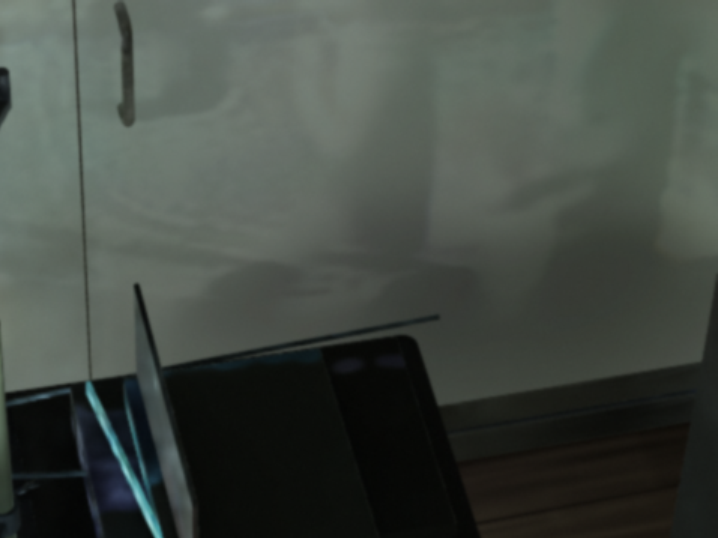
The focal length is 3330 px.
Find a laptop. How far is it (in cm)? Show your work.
Pixel: (215, 475)
Edge pixels: (126, 476), (339, 410)
Size in pixels = √((339 - 126)² + (476 - 410)²) = 223 px
True size ≈ 31.1 cm
Distance from the camera = focal length × true size / size in pixels = 3330 × 31.1 / 223 = 464.4 cm
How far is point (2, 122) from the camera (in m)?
4.628
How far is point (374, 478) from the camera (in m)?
4.540
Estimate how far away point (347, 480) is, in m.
4.474
